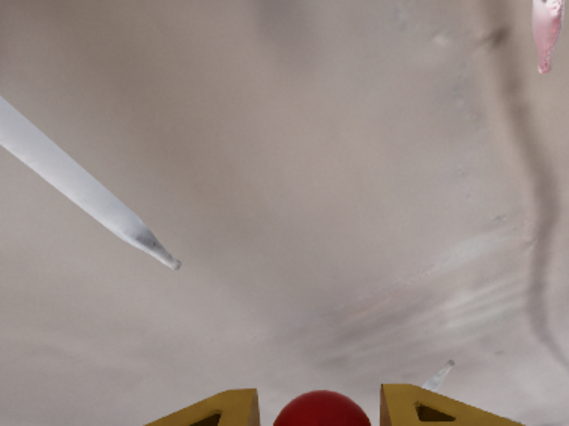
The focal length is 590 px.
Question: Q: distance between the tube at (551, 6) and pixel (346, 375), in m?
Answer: Approx. 0.197 m

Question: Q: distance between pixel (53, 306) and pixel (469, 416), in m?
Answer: Approx. 0.134 m

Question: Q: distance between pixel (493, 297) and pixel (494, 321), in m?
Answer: Approx. 0.028 m

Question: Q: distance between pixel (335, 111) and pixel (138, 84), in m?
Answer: Approx. 0.046 m

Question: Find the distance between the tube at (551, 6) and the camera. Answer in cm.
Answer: Approx. 12.2 cm

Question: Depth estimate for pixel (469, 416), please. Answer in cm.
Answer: Approx. 7.5 cm

